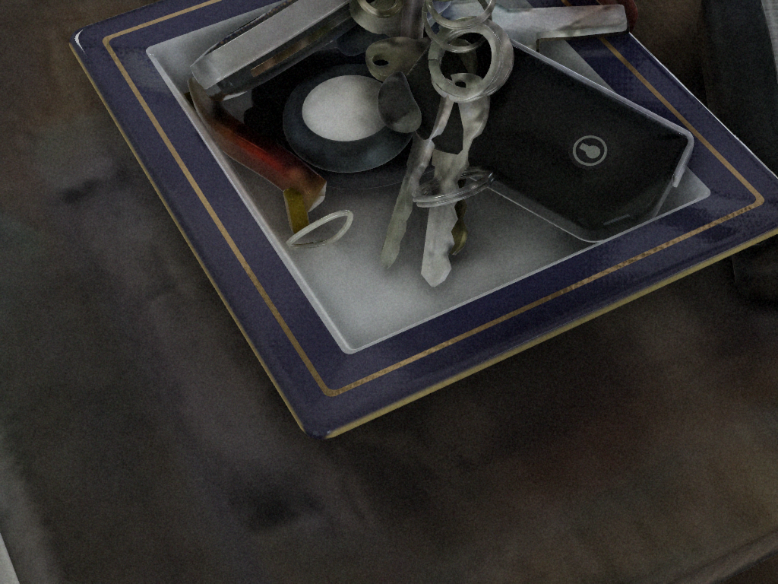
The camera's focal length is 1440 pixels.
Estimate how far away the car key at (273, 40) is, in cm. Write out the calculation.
Actual span ≈ 1.6 cm
Edge pixels: (259, 16), (289, 67)
Span in the image = √((289 − 259)² + (67 − 16)²) = 59 px
Depth = focal length × actual span ÷ span in the image = 1440 × 1.6 ÷ 59 = 39.1 cm
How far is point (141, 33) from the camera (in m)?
0.420
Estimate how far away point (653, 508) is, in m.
0.341
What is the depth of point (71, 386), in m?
0.369
